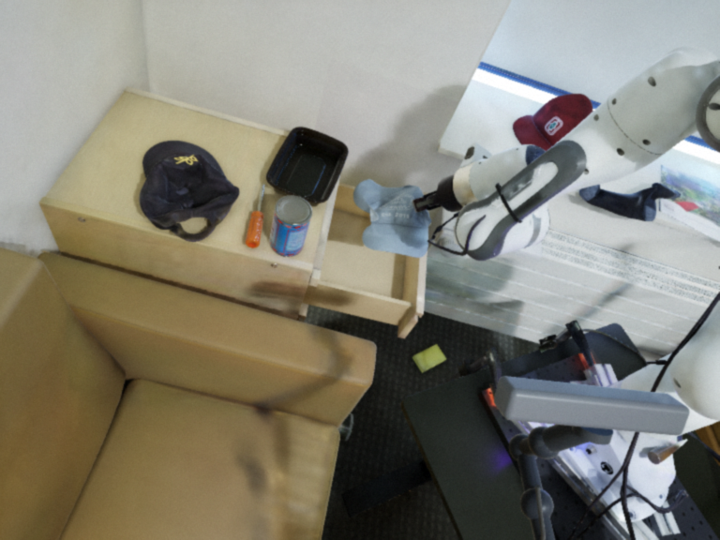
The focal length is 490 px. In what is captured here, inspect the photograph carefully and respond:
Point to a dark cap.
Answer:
(184, 166)

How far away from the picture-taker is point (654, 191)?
1354 millimetres

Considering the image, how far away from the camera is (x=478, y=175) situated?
896 mm

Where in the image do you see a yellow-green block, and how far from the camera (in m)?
(427, 358), 1.817 m

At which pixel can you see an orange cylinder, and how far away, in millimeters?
(255, 224), 1034 millimeters

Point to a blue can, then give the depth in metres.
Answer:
(288, 230), 0.971 metres

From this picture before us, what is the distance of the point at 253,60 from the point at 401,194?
1.638ft

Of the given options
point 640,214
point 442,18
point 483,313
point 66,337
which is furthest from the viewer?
point 483,313

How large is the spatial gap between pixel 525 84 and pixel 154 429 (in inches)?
55.23

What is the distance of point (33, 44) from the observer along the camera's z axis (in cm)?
81.8

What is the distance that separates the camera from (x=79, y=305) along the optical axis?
3.027 ft

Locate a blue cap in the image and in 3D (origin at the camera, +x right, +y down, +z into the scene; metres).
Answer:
(397, 232), at (0.080, -0.082, 1.064)

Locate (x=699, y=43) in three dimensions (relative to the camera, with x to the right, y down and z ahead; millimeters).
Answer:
(929, -619, 1344)

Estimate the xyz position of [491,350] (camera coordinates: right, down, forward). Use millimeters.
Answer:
(261, 159, 976)

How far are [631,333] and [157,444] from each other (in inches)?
58.33

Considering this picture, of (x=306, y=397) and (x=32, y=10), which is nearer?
(x=32, y=10)

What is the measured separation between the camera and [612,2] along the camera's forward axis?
4.262ft

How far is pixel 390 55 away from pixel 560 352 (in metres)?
0.772

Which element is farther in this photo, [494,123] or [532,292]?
[532,292]

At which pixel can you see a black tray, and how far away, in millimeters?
(305, 177), 1178 millimeters

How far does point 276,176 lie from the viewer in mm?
1140

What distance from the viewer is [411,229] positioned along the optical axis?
1.076 meters

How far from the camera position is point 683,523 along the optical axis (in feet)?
2.994
